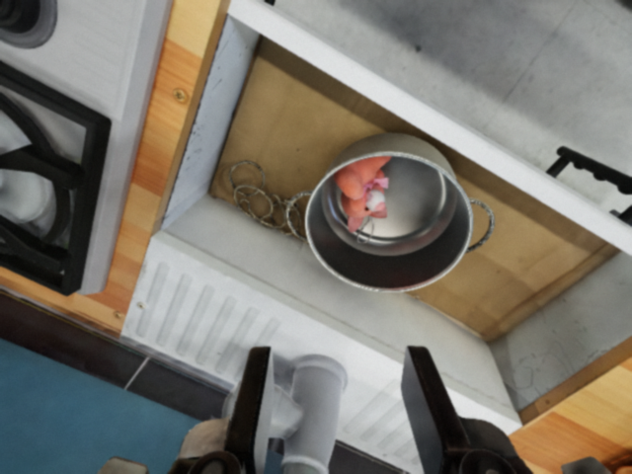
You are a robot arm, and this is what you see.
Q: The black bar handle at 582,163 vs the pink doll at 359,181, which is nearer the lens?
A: the pink doll
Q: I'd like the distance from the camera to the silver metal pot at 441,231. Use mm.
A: Maybe 287mm.
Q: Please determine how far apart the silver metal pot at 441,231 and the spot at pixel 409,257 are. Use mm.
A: Close to 35mm.
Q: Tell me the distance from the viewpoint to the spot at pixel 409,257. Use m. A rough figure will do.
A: The depth is 0.30m.
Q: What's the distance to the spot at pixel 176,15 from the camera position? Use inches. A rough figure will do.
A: The depth is 7in.
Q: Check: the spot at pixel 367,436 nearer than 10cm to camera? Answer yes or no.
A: No
